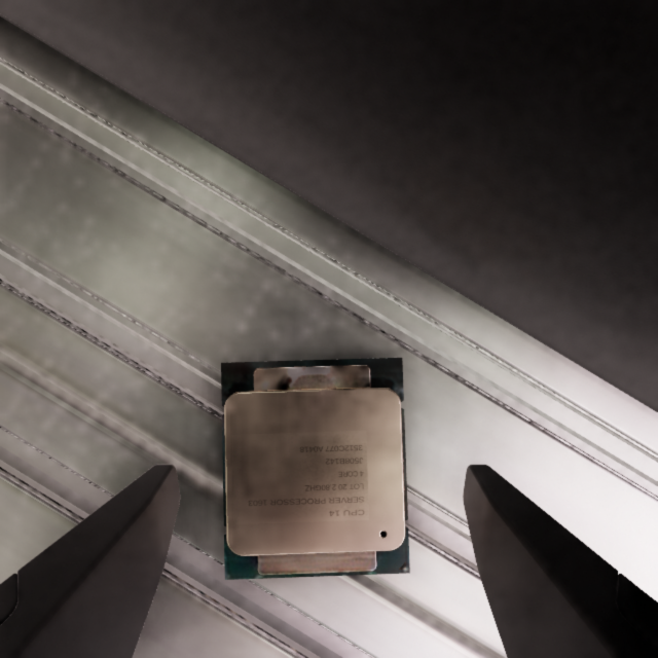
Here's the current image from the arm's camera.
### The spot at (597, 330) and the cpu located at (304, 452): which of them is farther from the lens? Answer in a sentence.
From the camera's viewpoint, the farther of the spot at (597, 330) and the cpu located at (304, 452) is the cpu located at (304, 452).

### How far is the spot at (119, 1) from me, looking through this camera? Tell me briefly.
The spot at (119, 1) is at a depth of 7.5cm.

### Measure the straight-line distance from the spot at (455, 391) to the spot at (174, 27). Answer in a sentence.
The distance from the spot at (455, 391) to the spot at (174, 27) is 9.6cm.

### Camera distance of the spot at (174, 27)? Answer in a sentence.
In this image, the depth of the spot at (174, 27) is roughly 7.3cm.

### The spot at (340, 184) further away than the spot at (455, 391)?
no

